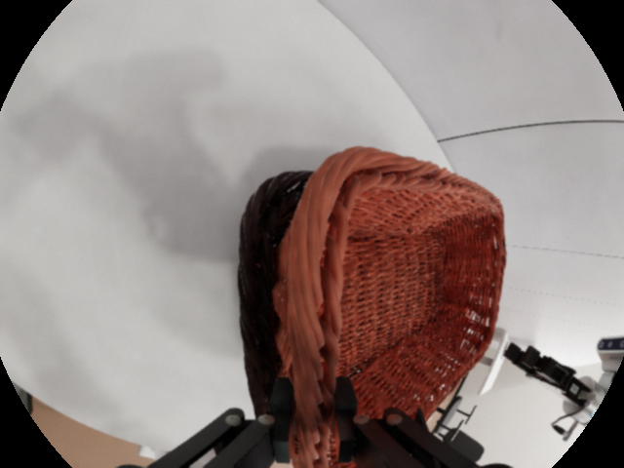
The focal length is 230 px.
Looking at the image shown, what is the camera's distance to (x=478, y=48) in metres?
0.171

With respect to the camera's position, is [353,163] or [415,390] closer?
[353,163]

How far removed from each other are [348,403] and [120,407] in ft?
0.783

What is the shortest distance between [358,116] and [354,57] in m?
0.097

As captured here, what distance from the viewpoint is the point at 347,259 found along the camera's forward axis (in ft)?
0.562

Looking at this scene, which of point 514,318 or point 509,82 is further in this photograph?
point 514,318

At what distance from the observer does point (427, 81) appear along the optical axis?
265 mm

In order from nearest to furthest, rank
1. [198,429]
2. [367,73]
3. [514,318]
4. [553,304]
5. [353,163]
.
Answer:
1. [353,163]
2. [198,429]
3. [367,73]
4. [553,304]
5. [514,318]

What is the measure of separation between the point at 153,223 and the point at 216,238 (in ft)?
0.179

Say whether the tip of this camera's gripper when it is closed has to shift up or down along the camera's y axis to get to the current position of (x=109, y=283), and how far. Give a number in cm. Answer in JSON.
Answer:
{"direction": "up", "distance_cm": 2.7}

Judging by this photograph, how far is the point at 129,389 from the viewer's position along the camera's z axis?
0.434 feet

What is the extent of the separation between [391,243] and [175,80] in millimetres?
250

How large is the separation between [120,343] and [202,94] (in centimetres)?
22.7

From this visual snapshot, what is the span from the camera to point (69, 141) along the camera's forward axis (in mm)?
100

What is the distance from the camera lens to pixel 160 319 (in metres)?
0.155

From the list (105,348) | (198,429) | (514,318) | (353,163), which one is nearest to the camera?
(353,163)

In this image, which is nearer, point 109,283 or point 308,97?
point 109,283

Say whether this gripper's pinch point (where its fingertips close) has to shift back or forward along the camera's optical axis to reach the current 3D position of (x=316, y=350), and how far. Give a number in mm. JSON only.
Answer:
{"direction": "back", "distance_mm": 23}

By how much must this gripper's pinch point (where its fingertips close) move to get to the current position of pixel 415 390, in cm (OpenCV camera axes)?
(9.7, 8.1, 8.9)

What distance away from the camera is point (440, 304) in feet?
0.878

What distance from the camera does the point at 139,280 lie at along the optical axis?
5.72 inches

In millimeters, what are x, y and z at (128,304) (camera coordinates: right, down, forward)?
(-149, 57, 139)

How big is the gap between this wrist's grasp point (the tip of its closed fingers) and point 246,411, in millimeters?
195

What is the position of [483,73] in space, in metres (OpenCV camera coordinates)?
(0.234, -0.220, 0.199)

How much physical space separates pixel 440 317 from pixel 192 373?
30.8cm

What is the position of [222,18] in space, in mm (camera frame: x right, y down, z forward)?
(-92, -224, 152)

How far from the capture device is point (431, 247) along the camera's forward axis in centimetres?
25.0
